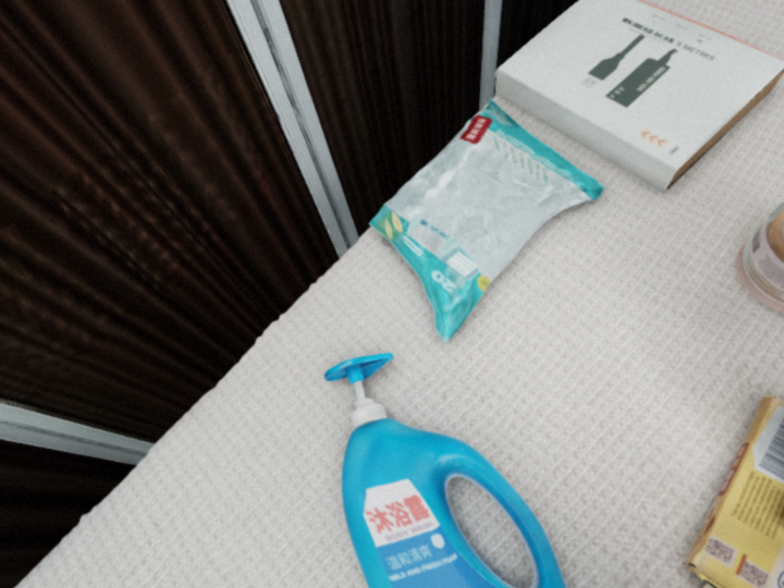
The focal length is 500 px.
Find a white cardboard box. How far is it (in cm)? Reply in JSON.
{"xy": [598, 57], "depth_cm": 54.8}
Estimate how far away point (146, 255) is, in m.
0.639
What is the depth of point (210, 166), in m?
0.615
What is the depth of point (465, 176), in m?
0.518
